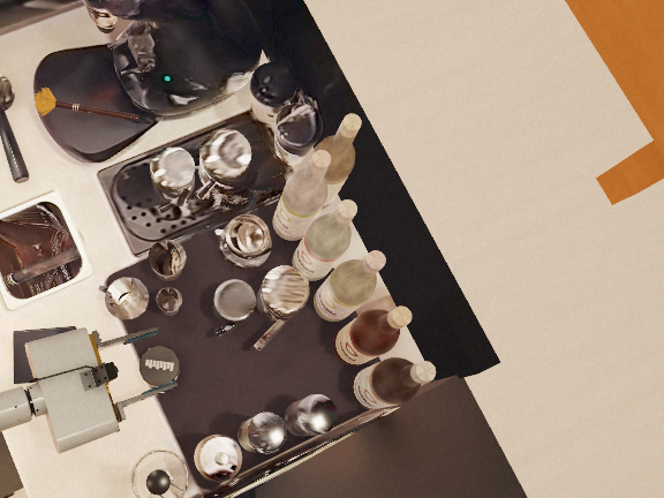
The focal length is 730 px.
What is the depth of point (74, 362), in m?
1.054
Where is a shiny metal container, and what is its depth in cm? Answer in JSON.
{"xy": [286, 302], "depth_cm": 115.2}
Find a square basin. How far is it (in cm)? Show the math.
Position in the image: (36, 249)
Opposite edges: (16, 205), (51, 294)
Size in the image = sqrt((51 - 16)^2 + (294 - 205)^2) = 96 px
Actual size: about 17.2 cm
Depth = focal length * actual size / size in the image = 730 * 17.2 / 96 = 130.8 cm
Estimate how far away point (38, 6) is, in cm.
128.6
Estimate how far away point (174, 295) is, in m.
1.209
